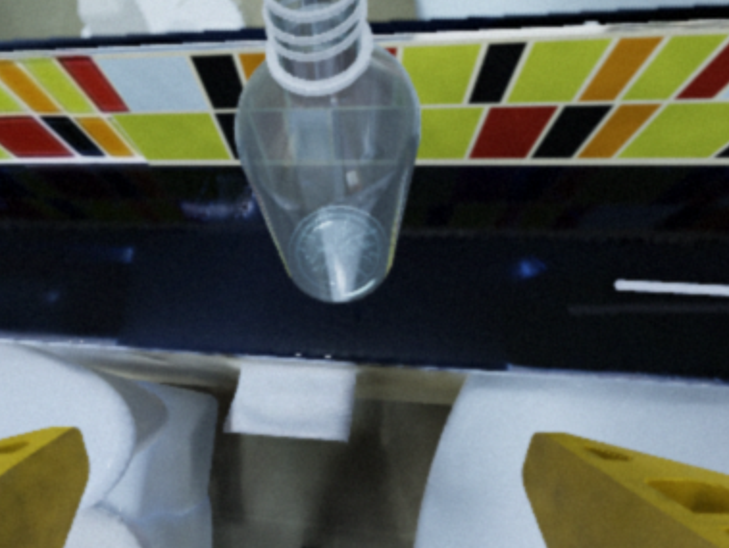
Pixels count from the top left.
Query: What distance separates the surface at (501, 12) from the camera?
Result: 19.0 cm.
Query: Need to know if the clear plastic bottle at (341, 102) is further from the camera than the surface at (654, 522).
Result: Yes.
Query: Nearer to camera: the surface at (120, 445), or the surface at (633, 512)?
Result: The surface at (633, 512).
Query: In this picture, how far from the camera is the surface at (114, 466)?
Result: 37.1 cm.
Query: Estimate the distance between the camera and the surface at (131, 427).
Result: 39.1 cm.
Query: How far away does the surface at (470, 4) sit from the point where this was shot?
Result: 18.5 cm.
